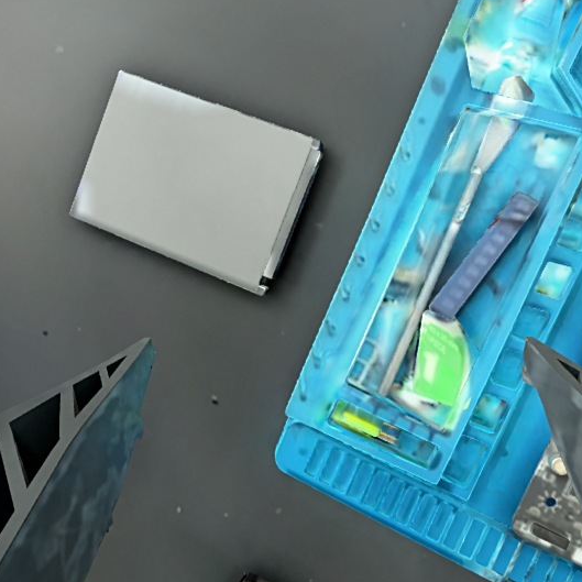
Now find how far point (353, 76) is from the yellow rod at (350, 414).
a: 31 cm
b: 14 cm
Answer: b
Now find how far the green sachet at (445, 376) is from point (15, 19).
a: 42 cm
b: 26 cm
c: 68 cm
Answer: b
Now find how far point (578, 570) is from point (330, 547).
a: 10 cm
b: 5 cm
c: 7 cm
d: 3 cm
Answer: a
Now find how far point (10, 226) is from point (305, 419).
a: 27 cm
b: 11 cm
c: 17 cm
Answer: c
